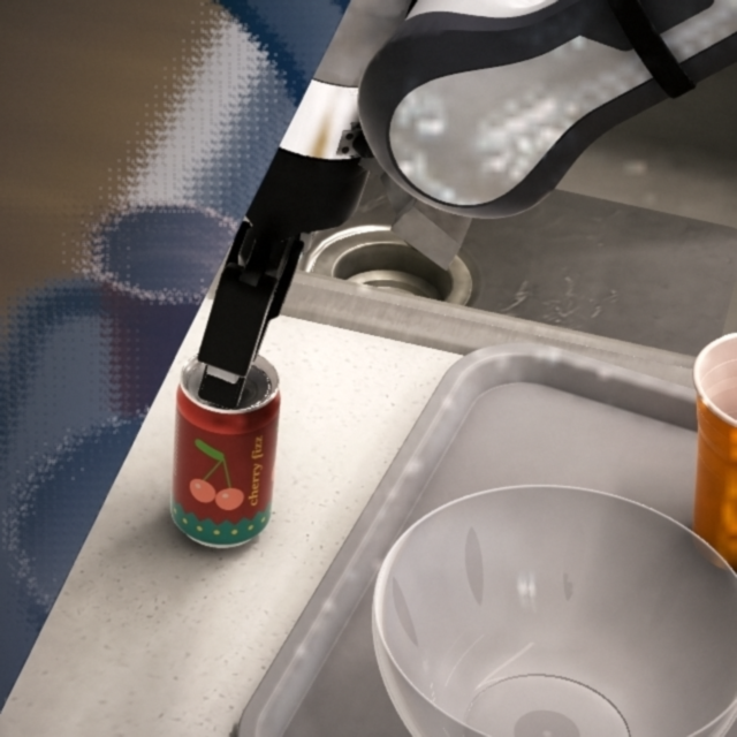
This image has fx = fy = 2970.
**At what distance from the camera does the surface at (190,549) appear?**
Approx. 1.66 metres

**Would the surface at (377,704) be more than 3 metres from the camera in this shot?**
No

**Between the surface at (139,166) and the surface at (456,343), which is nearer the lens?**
The surface at (139,166)

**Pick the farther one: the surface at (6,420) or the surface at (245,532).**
The surface at (245,532)

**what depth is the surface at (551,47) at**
Approx. 1.29 metres

